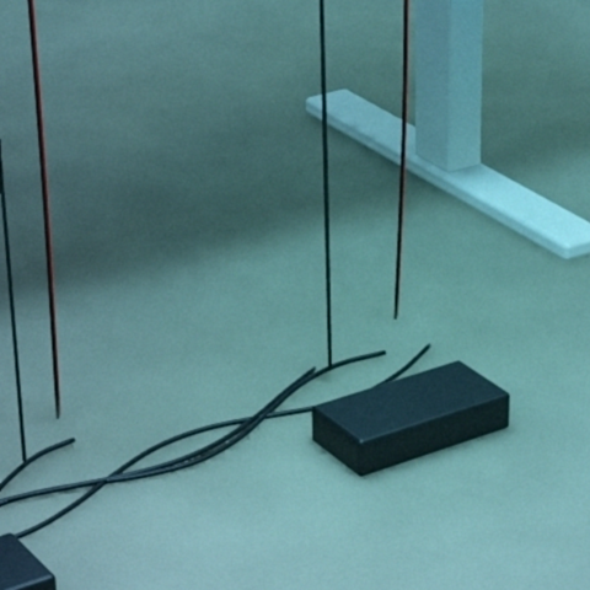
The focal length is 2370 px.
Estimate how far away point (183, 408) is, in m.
2.938
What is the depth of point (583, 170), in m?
3.621
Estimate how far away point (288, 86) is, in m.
3.943
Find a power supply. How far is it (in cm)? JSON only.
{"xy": [352, 435], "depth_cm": 277.6}
